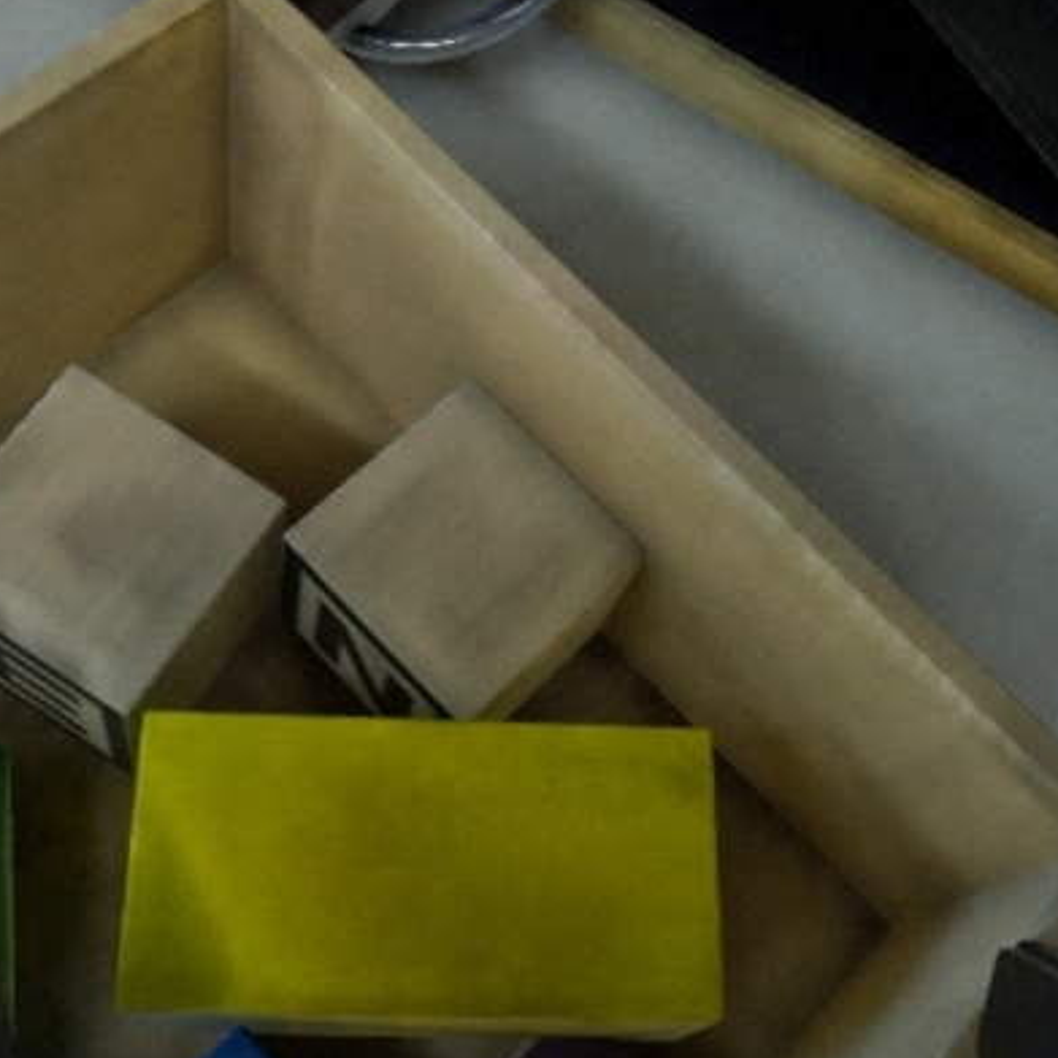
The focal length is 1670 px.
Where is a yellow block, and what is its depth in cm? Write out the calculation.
Location: (353, 815)
Opposite edges: (127, 871), (717, 881)
Size in pixels = sqrt((717 - 127)**2 + (881 - 871)**2) = 590 px
Real size ~ 5.9 cm
Distance from the camera = focal length * real size / size in pixels = 1670 * 5.9 / 590 = 16.7 cm
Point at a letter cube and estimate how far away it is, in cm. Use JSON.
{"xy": [117, 618], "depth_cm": 17.4}
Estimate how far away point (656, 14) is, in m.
0.247
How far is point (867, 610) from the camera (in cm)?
16.0
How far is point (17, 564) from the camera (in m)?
0.175
